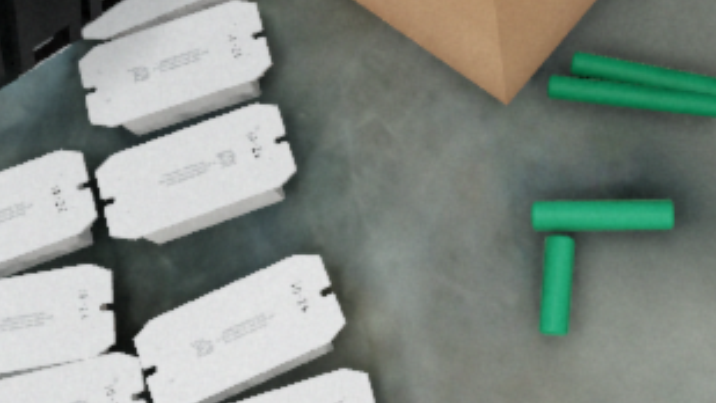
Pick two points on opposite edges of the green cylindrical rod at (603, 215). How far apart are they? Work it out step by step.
Physical size: about 5.9 cm
Edges: (531, 215), (674, 215)
Apparent size = 674 - 531 = 143 px
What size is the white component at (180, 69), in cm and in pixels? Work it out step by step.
Physical size: about 8.4 cm
Edges: (86, 101), (266, 41)
Apparent size = sqrt((266 - 86)^2 + (101 - 41)^2) = 190 px
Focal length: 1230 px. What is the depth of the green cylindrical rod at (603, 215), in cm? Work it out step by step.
Distance = focal length * physical size / apparent size = 1230 * 5.9 / 143 = 50.7 cm
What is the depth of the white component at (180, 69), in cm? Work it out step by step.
Distance = focal length * physical size / apparent size = 1230 * 8.4 / 190 = 54.4 cm
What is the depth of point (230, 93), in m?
0.545
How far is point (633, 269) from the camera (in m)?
0.515
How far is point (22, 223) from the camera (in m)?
0.529
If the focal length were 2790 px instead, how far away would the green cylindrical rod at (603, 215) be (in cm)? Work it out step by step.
Distance = focal length * physical size / apparent size = 2790 * 5.9 / 143 = 115.1 cm
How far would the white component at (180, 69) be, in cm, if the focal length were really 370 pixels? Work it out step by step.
Distance = focal length * physical size / apparent size = 370 * 8.4 / 190 = 16.4 cm
